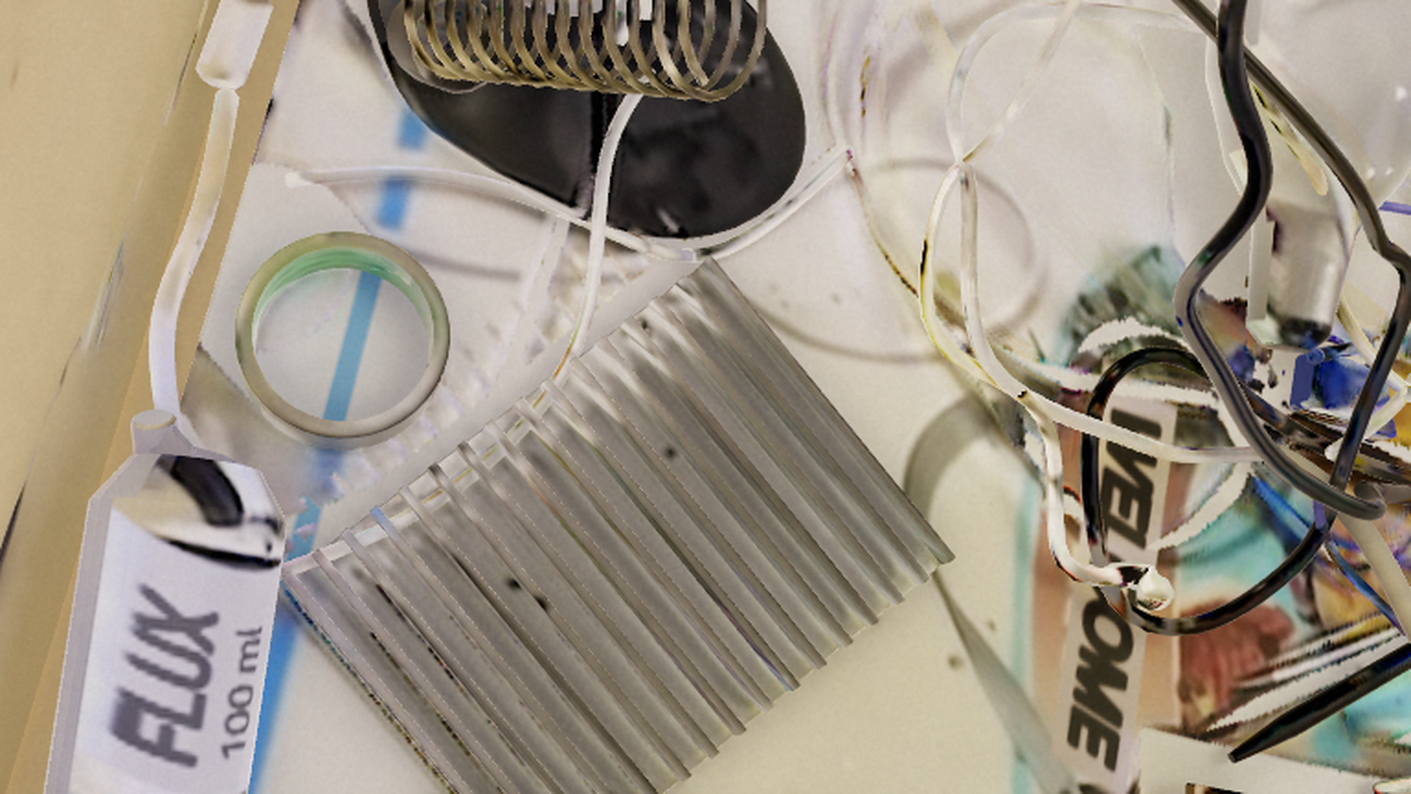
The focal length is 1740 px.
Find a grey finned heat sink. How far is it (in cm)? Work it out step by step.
Position in the image: (693, 465)
Edge pixels: (410, 738), (828, 399)
Size in the image = √((828 - 410)² + (738 - 399)²) = 538 px
Actual size ≈ 12.6 cm
Distance = focal length × actual size / size in the image = 1740 × 12.6 / 538 = 40.8 cm
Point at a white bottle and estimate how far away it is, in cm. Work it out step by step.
Position in the image: (140, 629)
Edge pixels: (69, 624), (267, 654)
Size in the image = √((267 - 69)² + (654 - 624)²) = 200 px
Actual size ≈ 4.0 cm
Distance = focal length × actual size / size in the image = 1740 × 4.0 / 200 = 34.8 cm
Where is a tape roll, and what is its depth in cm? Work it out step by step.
Position in the image: (335, 432)
Edge pixels: (342, 231), (342, 450)
Size in the image = 450 - 231 = 219 px
Actual size ≈ 4.9 cm
Distance = focal length × actual size / size in the image = 1740 × 4.9 / 219 = 38.9 cm
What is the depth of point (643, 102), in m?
0.424
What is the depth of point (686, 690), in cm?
40.4
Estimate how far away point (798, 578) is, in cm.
40.7
